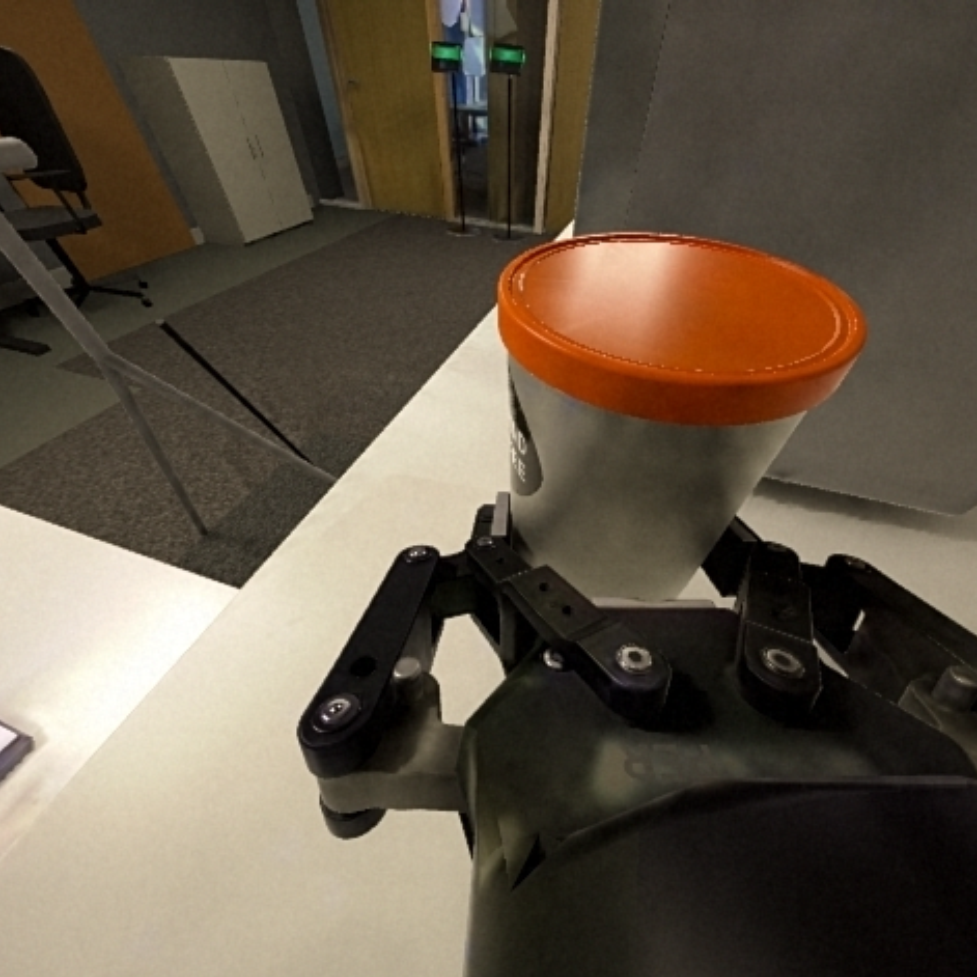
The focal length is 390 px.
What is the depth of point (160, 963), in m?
0.138
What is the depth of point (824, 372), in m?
0.064
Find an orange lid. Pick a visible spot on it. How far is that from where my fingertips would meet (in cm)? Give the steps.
Where the fingertips would meet: at (598, 508), depth ≈ 16.6 cm
Orange lid: at (581, 293), depth ≈ 8.4 cm
Ahead = object depth - fingertip depth = 8.4 - 16.6 = -8.2 cm
Right of the fingertips ≈ -1.8 cm
Down from the fingertips ≈ -4.8 cm
Straight-line distance = √(ahead² + right² + down²) = √((-8.2)² + (-1.8)² + (-4.8)²) = 9.7 cm
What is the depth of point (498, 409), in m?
0.370
